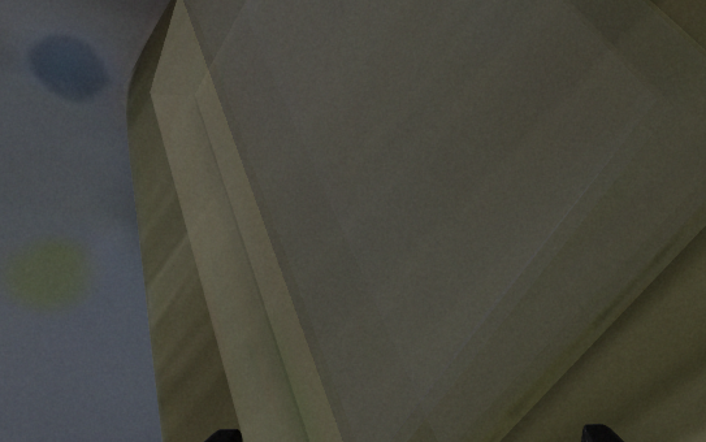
farther of pixel (641, 298) and pixel (185, 321) - Pixel (185, 321).
depth of pixel (632, 434) - 0.14 m.
relative depth pixel (224, 406) wrt pixel (659, 358) - 0.13 m.
